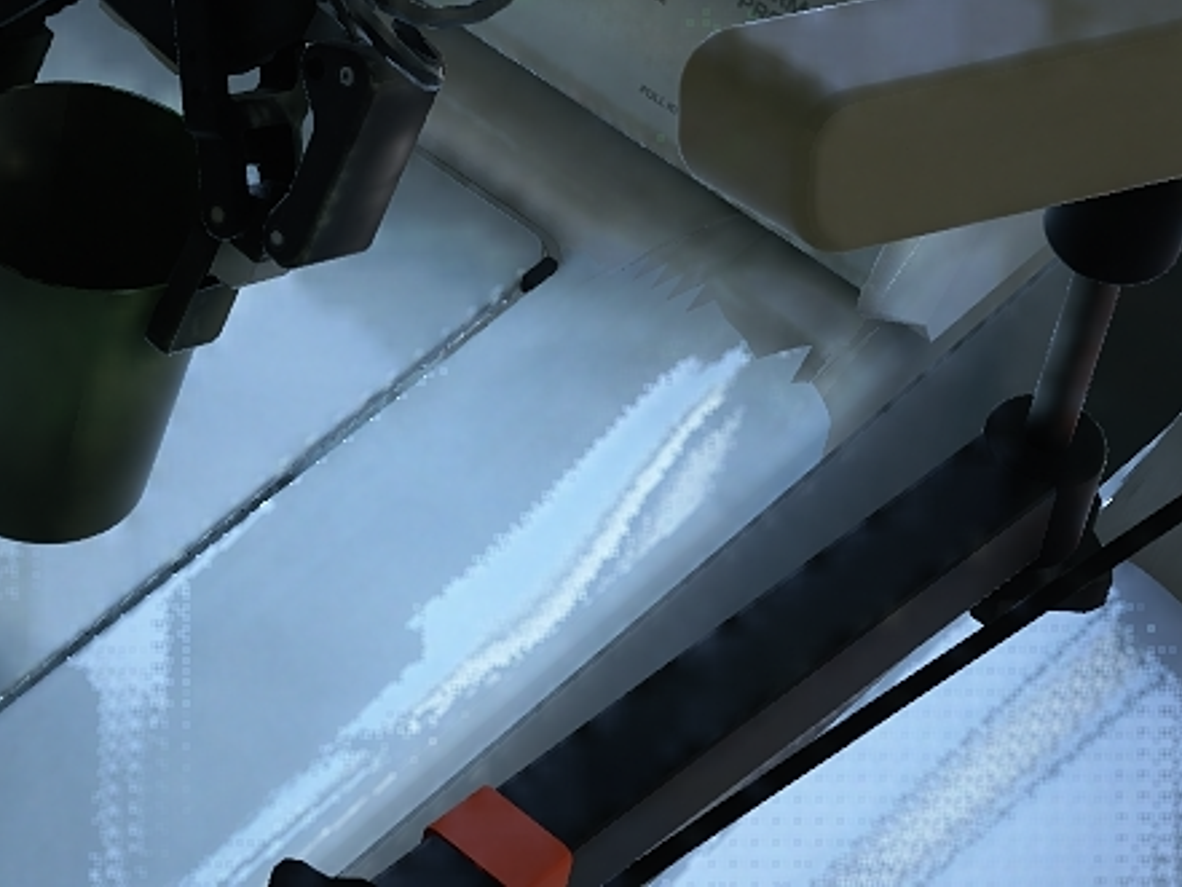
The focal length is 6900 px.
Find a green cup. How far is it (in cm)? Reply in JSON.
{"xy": [57, 462], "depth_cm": 170.4}
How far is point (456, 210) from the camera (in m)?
1.906
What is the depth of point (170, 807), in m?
1.741
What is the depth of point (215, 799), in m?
1.745
